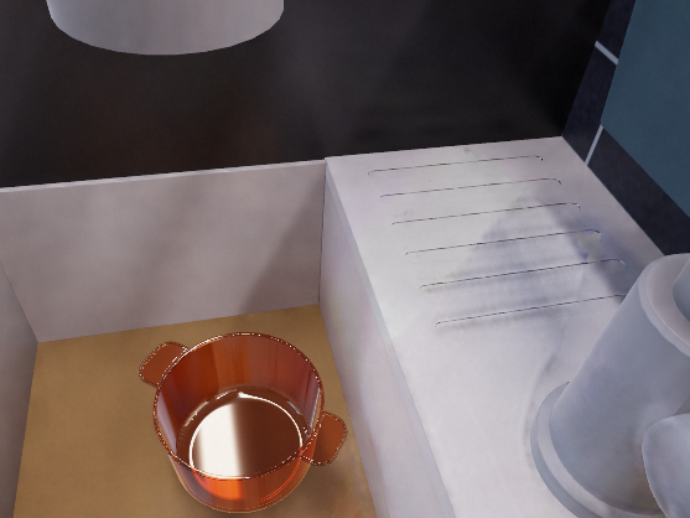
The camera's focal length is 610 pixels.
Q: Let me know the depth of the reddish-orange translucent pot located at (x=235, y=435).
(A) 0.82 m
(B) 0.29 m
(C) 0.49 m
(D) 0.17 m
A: (B) 0.29 m
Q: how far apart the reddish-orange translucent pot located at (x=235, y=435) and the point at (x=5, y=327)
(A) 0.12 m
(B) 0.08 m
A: (A) 0.12 m
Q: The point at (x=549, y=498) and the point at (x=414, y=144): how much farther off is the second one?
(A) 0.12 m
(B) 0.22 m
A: (A) 0.12 m
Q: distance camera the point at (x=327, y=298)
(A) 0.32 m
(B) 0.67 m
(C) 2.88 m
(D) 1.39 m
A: (A) 0.32 m
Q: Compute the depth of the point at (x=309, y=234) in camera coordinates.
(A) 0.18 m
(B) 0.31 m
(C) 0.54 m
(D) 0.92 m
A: (B) 0.31 m
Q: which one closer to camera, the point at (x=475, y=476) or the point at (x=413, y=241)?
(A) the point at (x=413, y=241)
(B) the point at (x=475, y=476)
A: (B) the point at (x=475, y=476)
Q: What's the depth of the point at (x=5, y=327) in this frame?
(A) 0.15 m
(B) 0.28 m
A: (B) 0.28 m
